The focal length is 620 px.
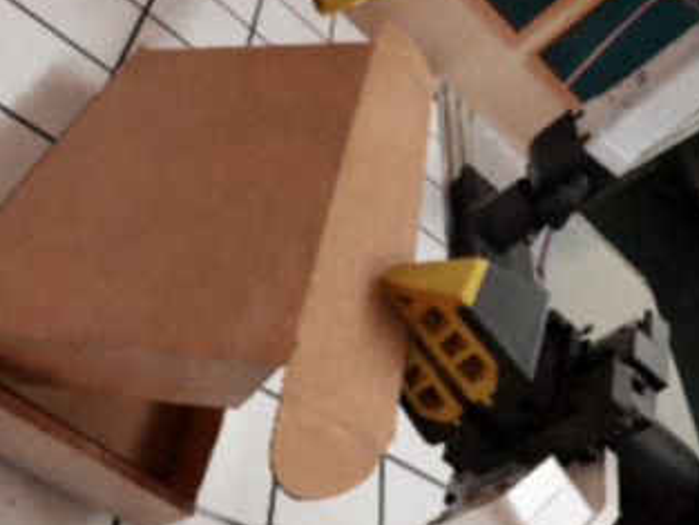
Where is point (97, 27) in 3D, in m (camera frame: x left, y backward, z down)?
(0.202, -0.486, -0.182)

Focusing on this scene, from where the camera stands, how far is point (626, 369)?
0.780ft

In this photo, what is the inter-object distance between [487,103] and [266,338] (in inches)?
34.90

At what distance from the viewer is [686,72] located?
24.35 inches

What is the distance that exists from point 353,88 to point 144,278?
175 mm

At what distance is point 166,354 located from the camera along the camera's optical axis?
0.711ft

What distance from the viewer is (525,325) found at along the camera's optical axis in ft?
0.833

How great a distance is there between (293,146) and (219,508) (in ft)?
0.694

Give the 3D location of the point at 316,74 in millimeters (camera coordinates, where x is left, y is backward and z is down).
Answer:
(23, -375, -105)

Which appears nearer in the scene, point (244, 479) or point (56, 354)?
point (56, 354)

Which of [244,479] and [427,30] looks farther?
[427,30]

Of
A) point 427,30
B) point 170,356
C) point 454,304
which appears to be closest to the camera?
point 170,356

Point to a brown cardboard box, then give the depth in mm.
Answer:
(39, 336), 217 mm

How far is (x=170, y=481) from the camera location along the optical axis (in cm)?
32.1

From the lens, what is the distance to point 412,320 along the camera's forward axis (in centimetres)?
25.7

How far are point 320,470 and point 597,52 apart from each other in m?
0.924

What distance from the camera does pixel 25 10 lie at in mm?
439

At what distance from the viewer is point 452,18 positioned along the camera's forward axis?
3.086 feet
